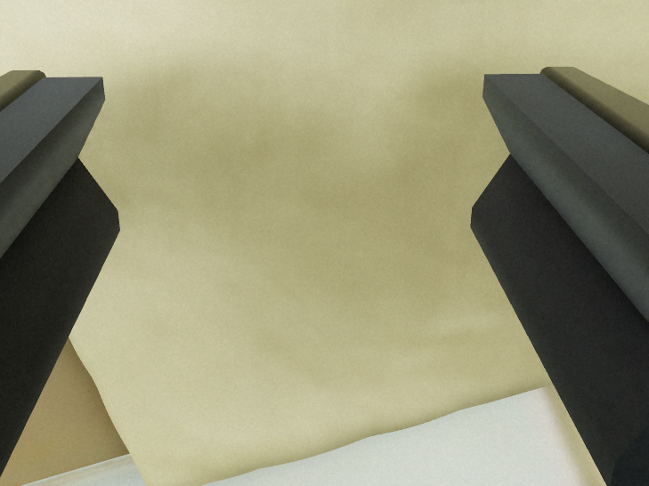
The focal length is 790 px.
The distance from the fingertips to the spot at (414, 258) is 8.6 centimetres.
The distance from the fingertips to the spot at (453, 157) is 7.8 centimetres.
In gripper coordinates, the offset from the fingertips to the spot at (166, 481) is 3.6 centimetres to the left, 11.6 centimetres down and 6.6 centimetres forward.
